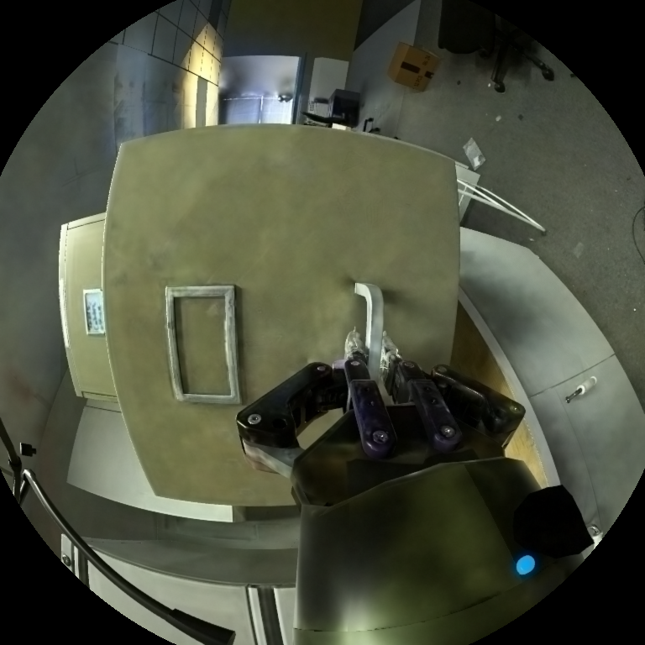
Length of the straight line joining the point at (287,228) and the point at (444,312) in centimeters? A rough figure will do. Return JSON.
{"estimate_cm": 15}

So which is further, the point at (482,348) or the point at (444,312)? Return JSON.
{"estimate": "point at (482,348)"}

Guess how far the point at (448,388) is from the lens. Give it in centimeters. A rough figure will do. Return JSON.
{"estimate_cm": 13}

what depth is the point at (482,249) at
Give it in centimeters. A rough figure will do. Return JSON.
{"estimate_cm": 61}

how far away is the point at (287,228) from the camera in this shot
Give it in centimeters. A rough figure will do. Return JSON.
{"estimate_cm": 16}

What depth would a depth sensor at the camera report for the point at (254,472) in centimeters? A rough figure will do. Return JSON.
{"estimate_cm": 19}

